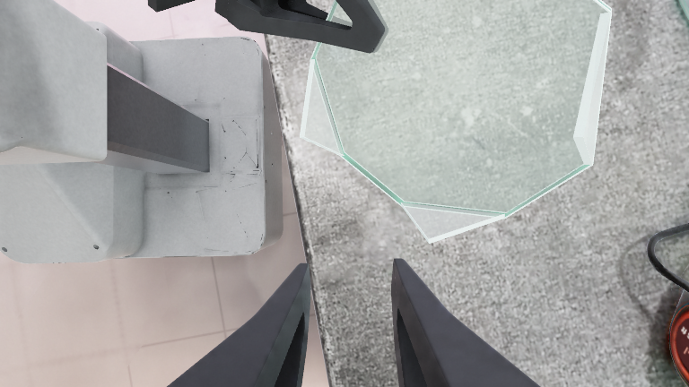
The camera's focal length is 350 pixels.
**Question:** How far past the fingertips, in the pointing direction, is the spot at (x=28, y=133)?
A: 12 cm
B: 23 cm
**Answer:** B

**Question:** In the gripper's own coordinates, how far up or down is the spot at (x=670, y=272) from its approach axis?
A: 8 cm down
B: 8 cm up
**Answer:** A

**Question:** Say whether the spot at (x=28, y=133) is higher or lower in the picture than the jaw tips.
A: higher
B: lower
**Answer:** A

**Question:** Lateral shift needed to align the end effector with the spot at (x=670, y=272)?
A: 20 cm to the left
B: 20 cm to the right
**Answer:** B

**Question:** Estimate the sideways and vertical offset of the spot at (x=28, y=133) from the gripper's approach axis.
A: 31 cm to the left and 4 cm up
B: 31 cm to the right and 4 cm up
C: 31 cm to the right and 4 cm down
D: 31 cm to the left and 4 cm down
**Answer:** D

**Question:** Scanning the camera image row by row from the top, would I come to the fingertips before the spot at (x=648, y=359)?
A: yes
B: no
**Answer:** A

